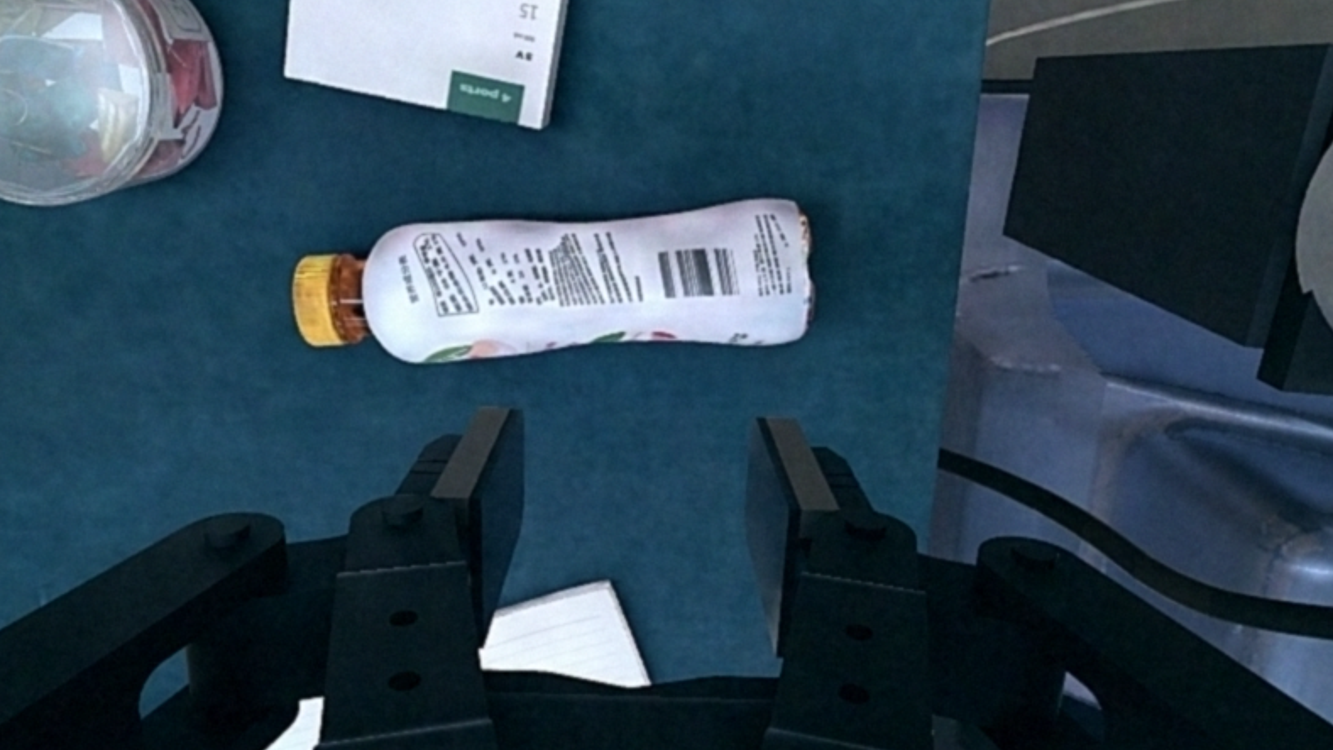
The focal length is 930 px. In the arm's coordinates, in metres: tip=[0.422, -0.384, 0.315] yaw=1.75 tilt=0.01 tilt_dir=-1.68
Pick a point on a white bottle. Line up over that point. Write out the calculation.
White bottle: pixel (721, 288)
Where the gripper would land: (650, 234)
Gap right in the picture ≈ 0.029 m
Gap up in the picture ≈ -0.018 m
Picture right, in the arm's axes = (cos(yaw), sin(yaw)) = (cos(1.75), sin(1.75)) = (-0.178, 0.984)
Picture up, in the arm's axes = (-sin(yaw), cos(yaw)) = (-0.984, -0.178)
Move = gap right × picture right + gap up × picture up = 0.029 × (-0.178, 0.984) + (-0.018) × (-0.984, -0.178) = (0.013, 0.032) m
Target = tip + move = (0.422, -0.384) + (0.013, 0.032) = (0.435, -0.352) m
Length of the move = √(0.013² + 0.032²) = 0.035 m
Lined up to begin with (within 0.02 m)? 0.035 ≥ 0.02, so no
